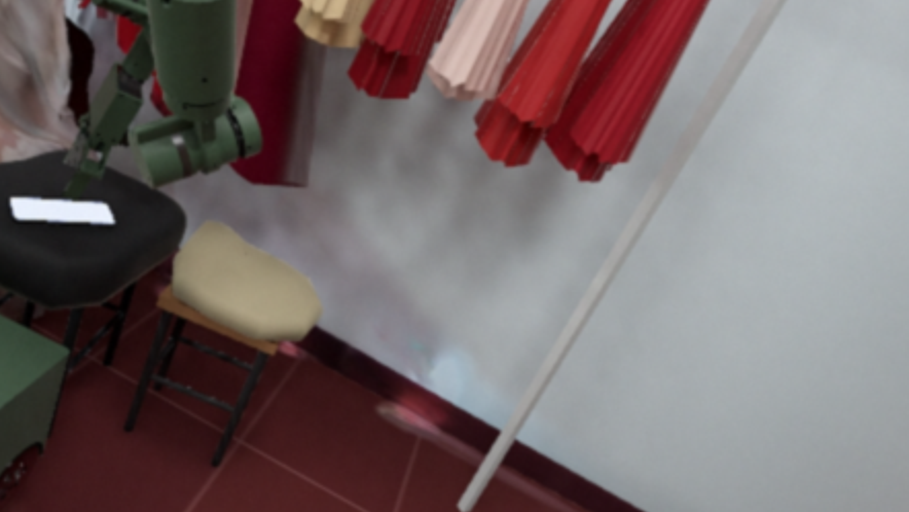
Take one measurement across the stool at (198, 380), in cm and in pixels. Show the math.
Real size ~ 22.0 cm
Edges: (148, 356), (247, 404)
Apparent size = sqrt((247 - 148)**2 + (404 - 356)**2) = 110 px
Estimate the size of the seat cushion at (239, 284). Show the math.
Real size ~ 29.8 cm
Edges: (181, 248), (310, 329)
Apparent size = sqrt((310 - 181)**2 + (329 - 248)**2) = 152 px
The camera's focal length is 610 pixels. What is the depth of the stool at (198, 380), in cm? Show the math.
Depth = focal length * real size / apparent size = 610 * 22.0 / 110 = 122.0 cm
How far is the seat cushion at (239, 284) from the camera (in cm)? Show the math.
Depth = focal length * real size / apparent size = 610 * 29.8 / 152 = 119.6 cm
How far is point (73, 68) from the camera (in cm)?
140.9
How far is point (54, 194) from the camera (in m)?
1.120
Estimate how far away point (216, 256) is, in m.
1.190
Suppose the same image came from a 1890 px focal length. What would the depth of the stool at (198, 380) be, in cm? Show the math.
Depth = focal length * real size / apparent size = 1890 * 22.0 / 110 = 378.0 cm
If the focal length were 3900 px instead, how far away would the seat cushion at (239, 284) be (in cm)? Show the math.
Depth = focal length * real size / apparent size = 3900 * 29.8 / 152 = 764.6 cm
